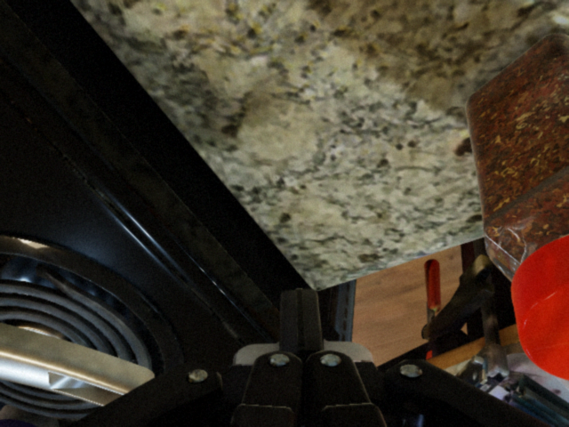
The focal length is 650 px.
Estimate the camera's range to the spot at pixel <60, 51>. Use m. approx. 0.312 meters
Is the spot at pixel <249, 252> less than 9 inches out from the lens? no
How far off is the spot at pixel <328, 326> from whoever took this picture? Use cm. approx. 45.3 centimeters
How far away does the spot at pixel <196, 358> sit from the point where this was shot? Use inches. approx. 16.2 inches
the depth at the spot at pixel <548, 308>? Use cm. approx. 20.7 centimeters
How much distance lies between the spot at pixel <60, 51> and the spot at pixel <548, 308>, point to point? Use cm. approx. 24.5 centimeters
